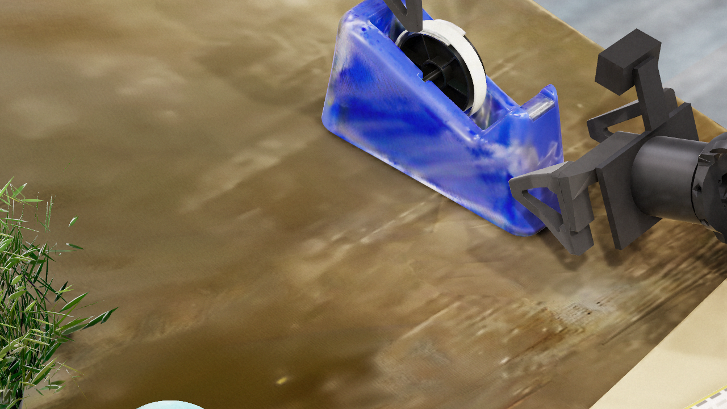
1. The point at (2, 19) closer than 100 centimeters to the lens?
Nope
2. At what distance from the camera does the point at (1, 50) appear?
Around 169 centimeters
3. From this vantage point, how far off is the potted green plant at (12, 375)?
Around 127 centimeters
4. Depth to the point at (320, 7), please.
Around 176 centimeters
5. what depth is the point at (149, 107) at
Around 165 centimeters
